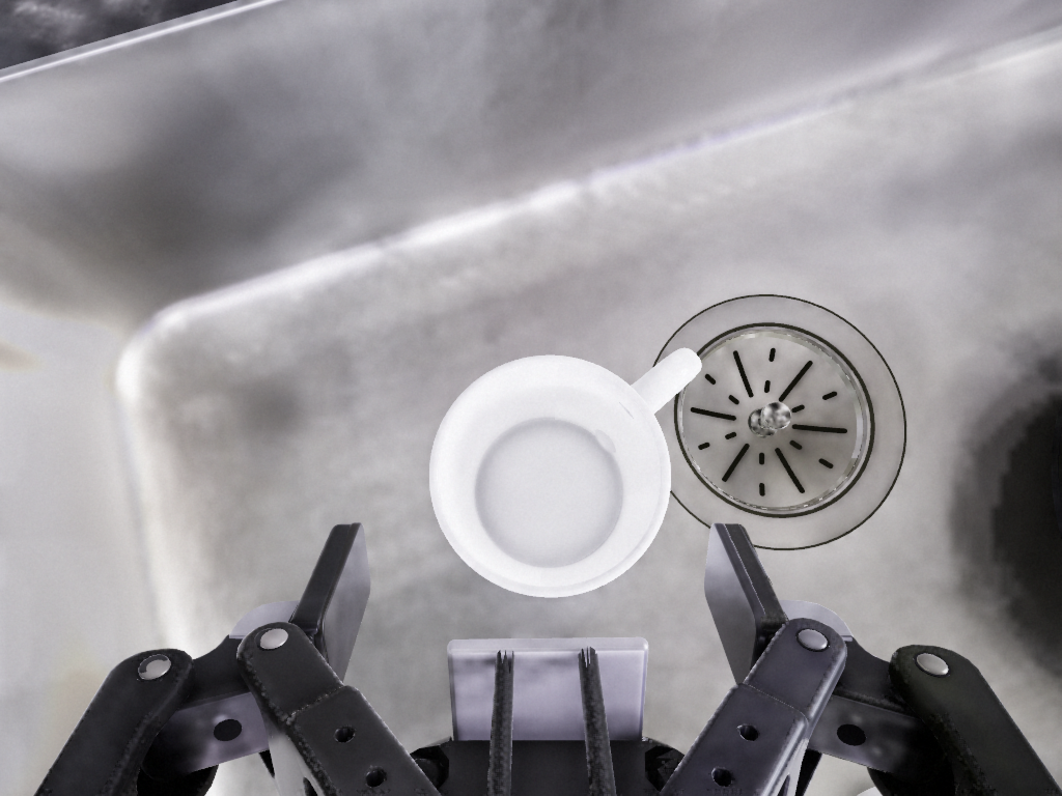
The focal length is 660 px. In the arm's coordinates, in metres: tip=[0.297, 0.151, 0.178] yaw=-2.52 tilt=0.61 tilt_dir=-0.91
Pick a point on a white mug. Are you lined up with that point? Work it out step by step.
White mug: pixel (525, 473)
Where the gripper would land if lowered vertically: (540, 531)
Gap right in the picture ≈ -0.007 m
Gap up in the picture ≈ 0.023 m
Picture right, in the arm's axes = (cos(yaw), sin(yaw)) = (cos(-2.52), sin(-2.52)) = (-0.813, -0.582)
Picture up, in the arm's axes = (-sin(yaw), cos(yaw)) = (0.582, -0.813)
Move = gap right * picture right + gap up * picture up = -0.007 * (-0.813, -0.582) + 0.023 * (0.582, -0.813) = (0.019, -0.015) m
Target = tip + move = (0.297, 0.151) + (0.019, -0.015) = (0.316, 0.136) m
Distance to move = sqrt(0.019^2 + (-0.015)^2) = 0.024 m
Lined up (within 0.02 m)? 0.024 >= 0.02, so no
